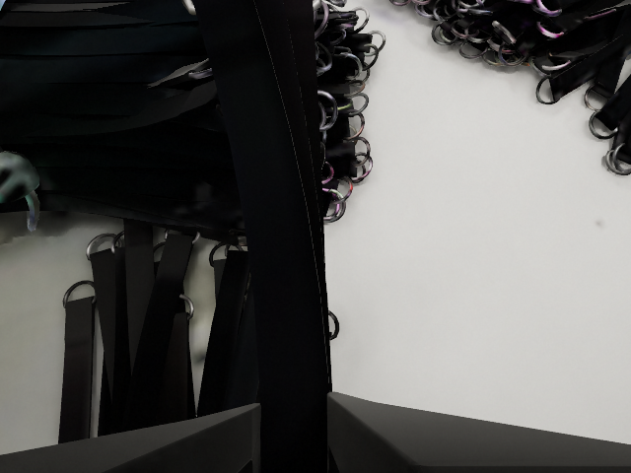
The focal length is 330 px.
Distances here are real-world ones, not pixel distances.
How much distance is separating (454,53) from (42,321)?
14.82 inches

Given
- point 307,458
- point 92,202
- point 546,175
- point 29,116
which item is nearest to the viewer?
point 307,458

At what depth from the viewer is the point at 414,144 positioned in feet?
0.859

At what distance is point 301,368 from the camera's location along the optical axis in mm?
82

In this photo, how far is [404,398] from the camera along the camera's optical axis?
20.1cm

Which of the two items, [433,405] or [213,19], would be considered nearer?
[213,19]

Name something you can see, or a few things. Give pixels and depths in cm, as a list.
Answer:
- black strap (277, 243): 8.8 cm

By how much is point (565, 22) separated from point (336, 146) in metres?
0.208

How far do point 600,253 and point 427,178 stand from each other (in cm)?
12.9

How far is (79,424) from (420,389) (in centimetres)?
20.0

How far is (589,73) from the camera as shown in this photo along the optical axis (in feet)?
0.904

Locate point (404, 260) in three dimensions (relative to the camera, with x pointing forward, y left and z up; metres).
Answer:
(0.230, -0.062, -0.017)

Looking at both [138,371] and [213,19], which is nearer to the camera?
[213,19]

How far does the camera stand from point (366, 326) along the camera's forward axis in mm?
215

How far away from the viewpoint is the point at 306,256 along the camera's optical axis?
0.283ft

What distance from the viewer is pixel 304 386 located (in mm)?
82

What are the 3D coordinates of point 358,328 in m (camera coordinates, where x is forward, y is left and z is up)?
(0.215, -0.028, -0.059)

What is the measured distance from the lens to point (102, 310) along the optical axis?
0.703 ft
